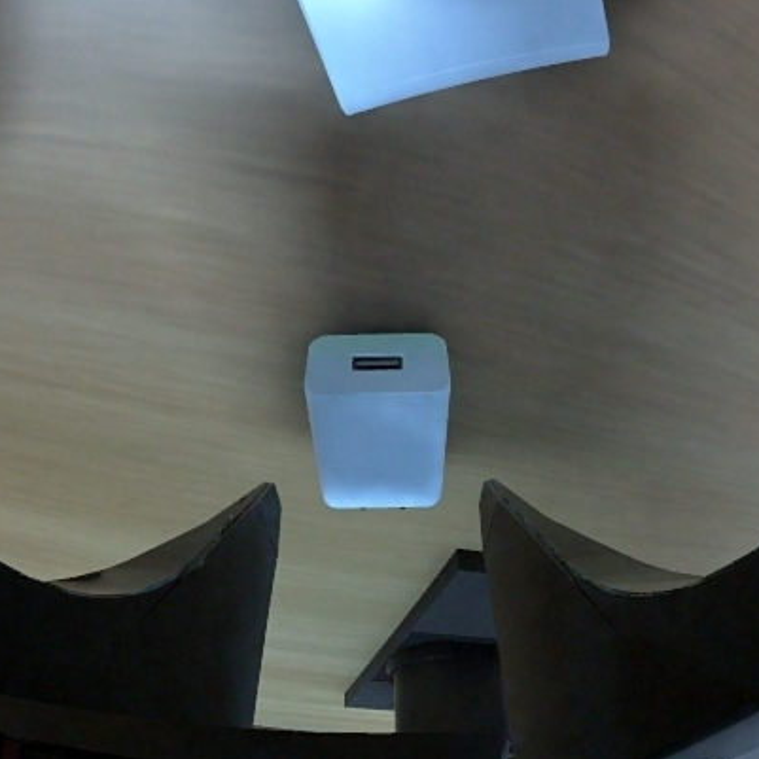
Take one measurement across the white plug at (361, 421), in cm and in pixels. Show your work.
True size ≈ 3.4 cm
Endpoints: (310, 421), (446, 421)
Size in the image = 446 - 310 = 136 px
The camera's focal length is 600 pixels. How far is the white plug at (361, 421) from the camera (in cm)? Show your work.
Distance = focal length × true size / size in the image = 600 × 3.4 / 136 = 15.0 cm
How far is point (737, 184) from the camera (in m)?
0.121
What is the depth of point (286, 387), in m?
0.174
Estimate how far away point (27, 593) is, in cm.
4.6
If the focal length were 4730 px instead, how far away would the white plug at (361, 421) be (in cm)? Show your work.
Distance = focal length × true size / size in the image = 4730 × 3.4 / 136 = 118.2 cm
